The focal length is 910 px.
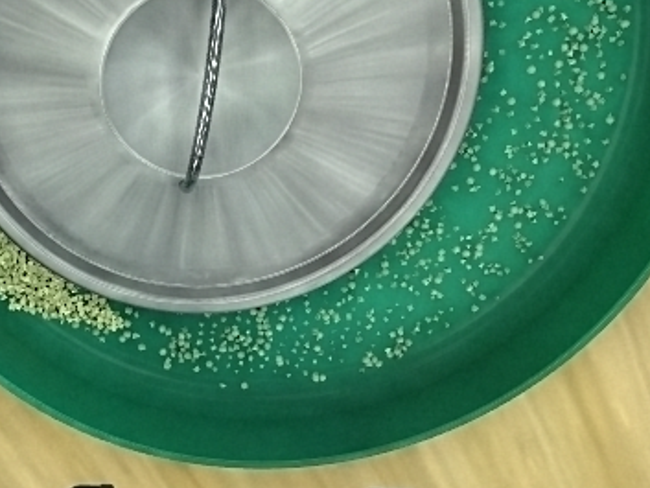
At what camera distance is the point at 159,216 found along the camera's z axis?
0.211 meters

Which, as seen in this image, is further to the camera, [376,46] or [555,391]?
[555,391]

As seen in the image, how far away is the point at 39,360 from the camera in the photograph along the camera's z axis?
0.730 ft

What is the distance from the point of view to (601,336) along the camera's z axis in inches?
10.02

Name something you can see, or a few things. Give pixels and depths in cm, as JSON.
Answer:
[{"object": "silver lid", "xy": [282, 43], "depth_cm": 19.5}]

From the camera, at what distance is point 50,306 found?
0.224 metres

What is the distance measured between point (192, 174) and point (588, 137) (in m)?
0.094

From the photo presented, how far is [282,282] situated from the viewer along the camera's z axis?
0.226m

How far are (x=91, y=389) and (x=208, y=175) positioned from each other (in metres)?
0.066

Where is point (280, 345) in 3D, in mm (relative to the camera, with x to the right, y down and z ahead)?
(-12, 26, 239)

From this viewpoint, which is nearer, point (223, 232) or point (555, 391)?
point (223, 232)

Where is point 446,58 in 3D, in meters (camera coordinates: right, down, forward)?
(0.026, -0.041, 0.209)

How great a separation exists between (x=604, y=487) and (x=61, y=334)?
16.1 centimetres

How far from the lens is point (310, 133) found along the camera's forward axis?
206mm

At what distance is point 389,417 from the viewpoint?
0.239 m

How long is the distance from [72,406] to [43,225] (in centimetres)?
4.6

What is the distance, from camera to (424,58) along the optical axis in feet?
0.679
